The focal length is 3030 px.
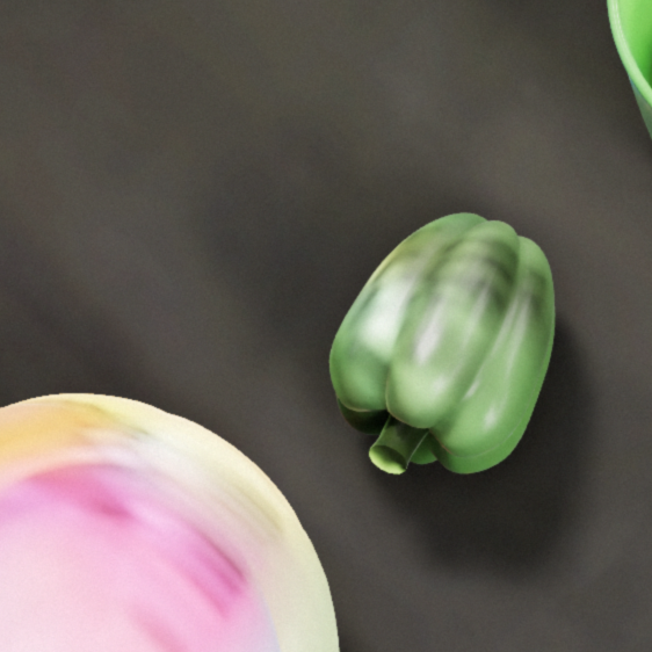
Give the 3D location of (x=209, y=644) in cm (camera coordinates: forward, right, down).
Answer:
(57.6, -2.2, 6.1)

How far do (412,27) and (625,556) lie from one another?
13.1 centimetres

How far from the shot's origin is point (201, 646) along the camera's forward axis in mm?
575

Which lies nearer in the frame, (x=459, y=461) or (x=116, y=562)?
(x=116, y=562)

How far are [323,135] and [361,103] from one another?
0.037 ft

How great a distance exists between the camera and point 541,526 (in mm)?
671

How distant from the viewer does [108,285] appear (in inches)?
27.10

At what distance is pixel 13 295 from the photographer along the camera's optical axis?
0.689 metres

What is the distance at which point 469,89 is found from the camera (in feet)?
2.269

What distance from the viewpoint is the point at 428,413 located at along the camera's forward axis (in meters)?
0.633

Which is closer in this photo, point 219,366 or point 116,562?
point 116,562

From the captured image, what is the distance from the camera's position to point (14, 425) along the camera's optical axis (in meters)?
0.600

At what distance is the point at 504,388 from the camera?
2.088 ft

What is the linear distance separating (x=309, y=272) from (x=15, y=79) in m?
0.082

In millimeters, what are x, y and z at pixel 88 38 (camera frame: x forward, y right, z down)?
(700, -55, -66)

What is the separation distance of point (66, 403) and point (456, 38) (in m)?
0.142
